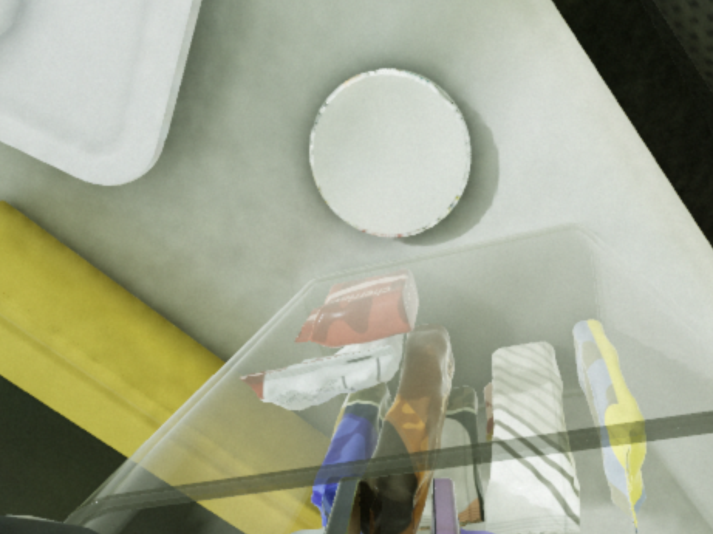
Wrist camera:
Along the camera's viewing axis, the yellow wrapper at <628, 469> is 14.8 centimetres out.
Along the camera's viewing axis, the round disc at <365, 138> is 20.9 centimetres out.
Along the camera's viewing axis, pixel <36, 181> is 25.8 centimetres out.
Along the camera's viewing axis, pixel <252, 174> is 23.6 centimetres out.
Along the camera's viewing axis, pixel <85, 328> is 23.5 centimetres out.
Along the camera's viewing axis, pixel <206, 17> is 21.8 centimetres out.
